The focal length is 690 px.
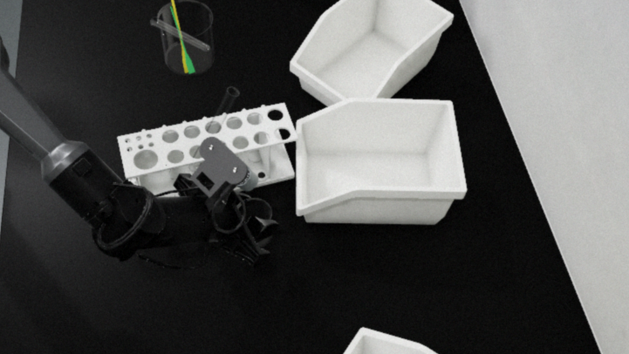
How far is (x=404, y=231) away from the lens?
0.995 meters

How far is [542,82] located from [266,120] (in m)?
0.406

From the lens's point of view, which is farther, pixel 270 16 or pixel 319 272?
pixel 270 16

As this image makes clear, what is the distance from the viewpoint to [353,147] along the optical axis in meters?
1.051

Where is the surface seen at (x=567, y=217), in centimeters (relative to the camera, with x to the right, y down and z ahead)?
(35.8, 5.7, 96.6)

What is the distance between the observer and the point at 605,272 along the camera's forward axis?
0.883 metres

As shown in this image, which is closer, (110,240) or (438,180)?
(110,240)

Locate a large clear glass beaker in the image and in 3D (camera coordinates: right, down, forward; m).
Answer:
(200,23), at (-0.189, -0.253, 1.133)

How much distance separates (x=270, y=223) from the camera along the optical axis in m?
0.890

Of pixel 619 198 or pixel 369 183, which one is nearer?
pixel 619 198

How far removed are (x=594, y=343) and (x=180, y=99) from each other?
0.710 m

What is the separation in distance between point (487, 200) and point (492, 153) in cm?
9.1

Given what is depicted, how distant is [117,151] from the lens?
1.039m

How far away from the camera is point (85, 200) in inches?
27.48

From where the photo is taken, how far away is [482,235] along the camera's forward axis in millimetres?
999

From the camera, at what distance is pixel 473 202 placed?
1030 millimetres

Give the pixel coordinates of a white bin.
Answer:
(363, 28)

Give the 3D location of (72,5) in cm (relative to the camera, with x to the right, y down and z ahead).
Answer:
(-42.2, -29.9, 120.1)

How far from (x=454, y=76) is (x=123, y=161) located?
0.576 m
